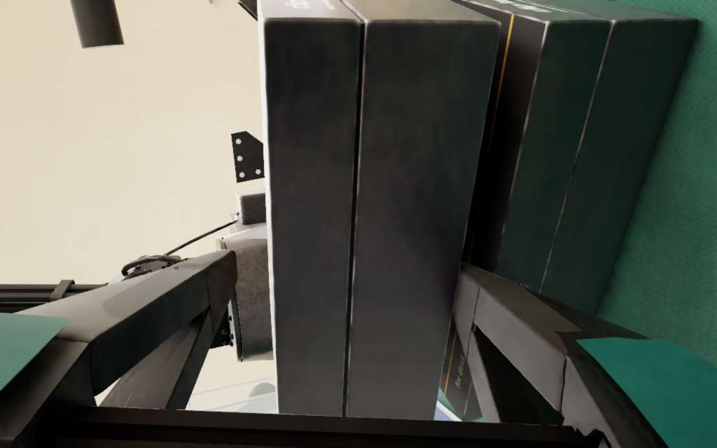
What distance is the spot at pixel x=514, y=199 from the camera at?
0.151 m.
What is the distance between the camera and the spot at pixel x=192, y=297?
0.130 m.
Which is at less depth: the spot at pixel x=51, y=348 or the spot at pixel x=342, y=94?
The spot at pixel x=51, y=348.
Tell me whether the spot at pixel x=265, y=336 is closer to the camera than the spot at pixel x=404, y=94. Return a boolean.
False
